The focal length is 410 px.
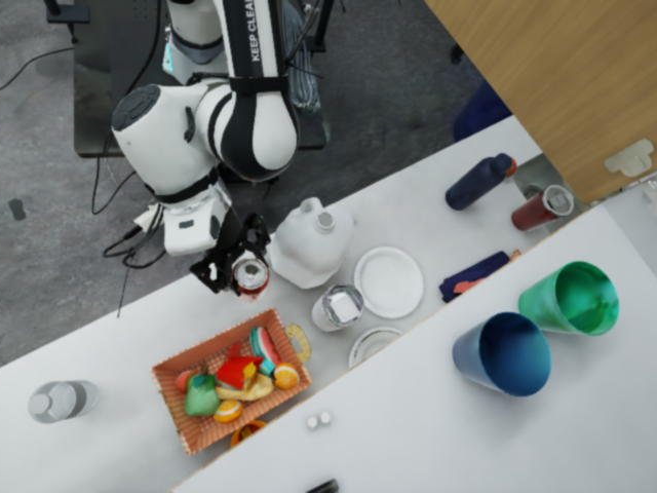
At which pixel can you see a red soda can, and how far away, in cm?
(244, 276), 69.1 cm

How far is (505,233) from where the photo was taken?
3.773 feet

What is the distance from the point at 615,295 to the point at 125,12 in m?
1.252

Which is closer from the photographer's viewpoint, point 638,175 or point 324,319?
point 638,175

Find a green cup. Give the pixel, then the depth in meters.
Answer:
(591, 297), 0.471 meters

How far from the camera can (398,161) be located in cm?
218.2

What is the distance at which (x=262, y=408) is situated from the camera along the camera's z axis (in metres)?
0.816

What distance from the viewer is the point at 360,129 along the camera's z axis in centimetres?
218.9

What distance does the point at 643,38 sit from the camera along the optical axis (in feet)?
1.449

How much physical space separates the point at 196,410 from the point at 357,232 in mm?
547

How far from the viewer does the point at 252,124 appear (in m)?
0.450

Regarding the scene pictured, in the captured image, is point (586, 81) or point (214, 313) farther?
point (214, 313)

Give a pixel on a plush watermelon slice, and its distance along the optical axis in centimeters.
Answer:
(266,347), 86.5 centimeters

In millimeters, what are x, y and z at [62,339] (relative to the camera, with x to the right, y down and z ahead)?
(-545, 190, 843)

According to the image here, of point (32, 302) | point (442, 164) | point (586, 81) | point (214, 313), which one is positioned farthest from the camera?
point (32, 302)

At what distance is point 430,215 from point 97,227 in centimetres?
141.7

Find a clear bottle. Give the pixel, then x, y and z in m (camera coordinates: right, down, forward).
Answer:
(65, 395), at (-0.436, 0.247, 0.682)

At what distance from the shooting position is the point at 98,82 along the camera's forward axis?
3.318 feet

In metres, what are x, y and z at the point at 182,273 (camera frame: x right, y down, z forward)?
(-0.631, 0.118, 1.776)

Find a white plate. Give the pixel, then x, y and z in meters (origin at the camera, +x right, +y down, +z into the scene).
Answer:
[399,285], at (0.179, 0.097, 1.035)

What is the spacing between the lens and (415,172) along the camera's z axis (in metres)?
1.146

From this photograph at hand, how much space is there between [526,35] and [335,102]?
1.749 metres

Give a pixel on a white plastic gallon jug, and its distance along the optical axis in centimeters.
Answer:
(319, 235), 78.6 centimeters
